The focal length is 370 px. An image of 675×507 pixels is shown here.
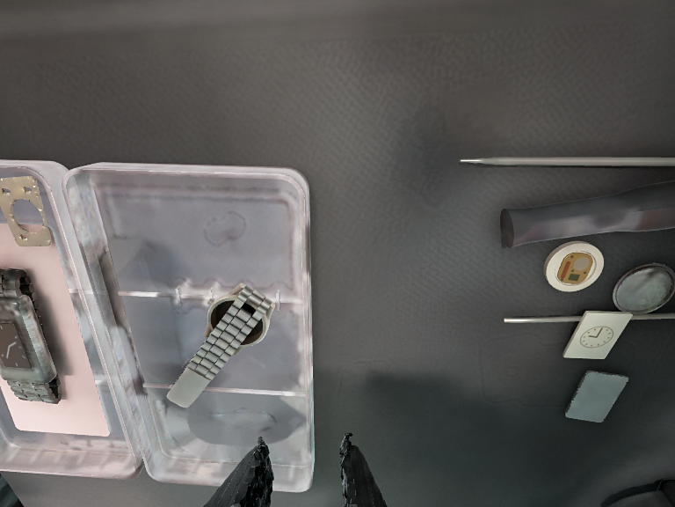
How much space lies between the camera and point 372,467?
0.692 feet

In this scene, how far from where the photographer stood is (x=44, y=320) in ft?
0.587

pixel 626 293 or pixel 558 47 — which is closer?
pixel 558 47

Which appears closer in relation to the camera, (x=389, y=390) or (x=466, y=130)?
(x=466, y=130)

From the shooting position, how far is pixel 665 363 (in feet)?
0.555

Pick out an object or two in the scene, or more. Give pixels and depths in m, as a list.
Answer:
- round wristwatch [228, 337]: 0.164 m
- blue-grey rectangular plate [604, 390]: 0.174 m
- round silvery disc [646, 280]: 0.152 m
- beige plate [14, 186]: 0.149 m
- screwdriver handle [600, 216]: 0.129 m
- rectangular clock-face plate [590, 336]: 0.160 m

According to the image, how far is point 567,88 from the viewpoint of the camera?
0.126m

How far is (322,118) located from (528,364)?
0.481 feet

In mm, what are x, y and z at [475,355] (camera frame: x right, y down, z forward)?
(66, 48, 174)

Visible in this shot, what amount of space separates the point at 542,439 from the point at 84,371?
243 millimetres

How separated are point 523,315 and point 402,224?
0.230 ft

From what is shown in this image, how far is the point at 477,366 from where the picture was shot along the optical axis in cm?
17.7

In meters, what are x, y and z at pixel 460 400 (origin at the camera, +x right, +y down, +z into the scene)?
(0.063, 0.074, 0.186)

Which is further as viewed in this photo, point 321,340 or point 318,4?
point 321,340

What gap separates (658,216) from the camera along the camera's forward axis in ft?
0.411

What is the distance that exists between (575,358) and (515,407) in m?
0.039

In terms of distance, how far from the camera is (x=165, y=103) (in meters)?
0.136

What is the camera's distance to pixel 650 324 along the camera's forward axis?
0.529 ft
